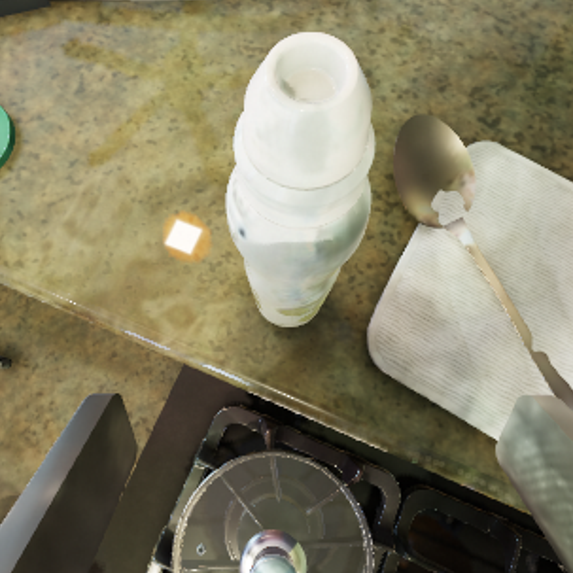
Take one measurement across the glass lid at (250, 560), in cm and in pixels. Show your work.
True size ~ 19.1 cm
Edges: (172, 560), (374, 560)
Apparent size = 374 - 172 = 202 px
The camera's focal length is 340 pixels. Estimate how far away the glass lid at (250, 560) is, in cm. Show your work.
Distance from the camera = focal length * true size / apparent size = 340 * 19.1 / 202 = 32.1 cm
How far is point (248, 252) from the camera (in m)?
0.118
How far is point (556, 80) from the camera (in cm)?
30.7
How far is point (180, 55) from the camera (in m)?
0.315
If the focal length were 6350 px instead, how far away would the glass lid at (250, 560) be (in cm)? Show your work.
Distance from the camera = focal length * true size / apparent size = 6350 * 19.1 / 202 = 600.4 cm
